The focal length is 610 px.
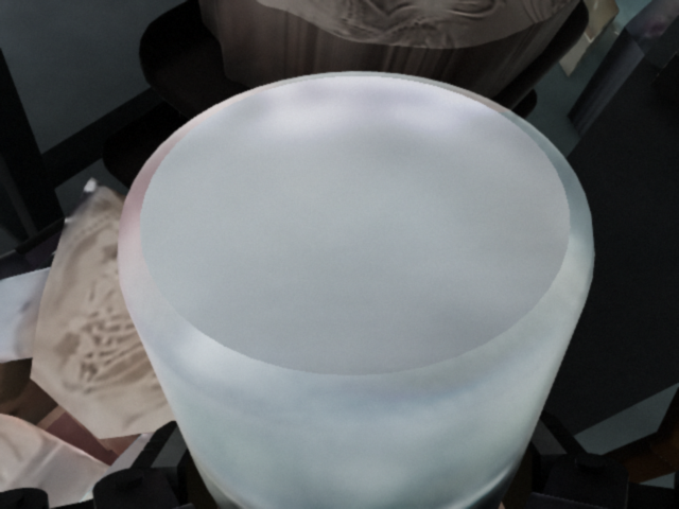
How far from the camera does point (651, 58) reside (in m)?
0.27

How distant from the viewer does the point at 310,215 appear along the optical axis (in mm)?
78

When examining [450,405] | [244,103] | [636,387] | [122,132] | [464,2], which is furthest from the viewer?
[122,132]

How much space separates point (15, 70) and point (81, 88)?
130mm

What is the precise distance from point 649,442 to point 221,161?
0.61 m

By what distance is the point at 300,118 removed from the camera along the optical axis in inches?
3.63

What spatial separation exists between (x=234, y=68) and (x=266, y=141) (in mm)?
452

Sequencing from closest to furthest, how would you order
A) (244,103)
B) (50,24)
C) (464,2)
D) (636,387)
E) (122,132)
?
(244,103), (636,387), (464,2), (122,132), (50,24)

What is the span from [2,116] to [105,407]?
0.42 metres

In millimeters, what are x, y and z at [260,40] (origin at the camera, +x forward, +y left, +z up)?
(464, 60, 164)

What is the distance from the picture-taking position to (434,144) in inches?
3.43

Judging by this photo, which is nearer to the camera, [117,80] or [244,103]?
[244,103]

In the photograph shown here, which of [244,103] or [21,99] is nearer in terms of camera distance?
[244,103]

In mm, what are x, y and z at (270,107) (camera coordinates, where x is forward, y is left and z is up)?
(94, 11, 23)

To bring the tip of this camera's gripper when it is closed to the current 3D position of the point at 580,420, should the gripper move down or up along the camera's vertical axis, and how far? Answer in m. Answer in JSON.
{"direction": "down", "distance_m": 0.086}

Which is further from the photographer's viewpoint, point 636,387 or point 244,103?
point 636,387

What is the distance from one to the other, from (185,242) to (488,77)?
488 millimetres

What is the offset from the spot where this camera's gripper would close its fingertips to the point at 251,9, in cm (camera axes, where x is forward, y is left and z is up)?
(29.2, 6.8, 22.4)

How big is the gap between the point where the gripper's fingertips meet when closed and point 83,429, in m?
0.44

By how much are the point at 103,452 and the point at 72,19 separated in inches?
42.32

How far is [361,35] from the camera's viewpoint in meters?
0.44

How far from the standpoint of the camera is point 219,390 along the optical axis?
0.213ft

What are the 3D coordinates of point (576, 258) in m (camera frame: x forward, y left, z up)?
(0.073, -0.028, 0.000)

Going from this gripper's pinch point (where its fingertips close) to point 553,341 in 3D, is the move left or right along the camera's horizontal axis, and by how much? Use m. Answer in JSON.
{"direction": "right", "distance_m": 0.020}

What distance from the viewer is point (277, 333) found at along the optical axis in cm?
6.6

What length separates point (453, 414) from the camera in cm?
6.4

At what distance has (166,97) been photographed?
1.715ft
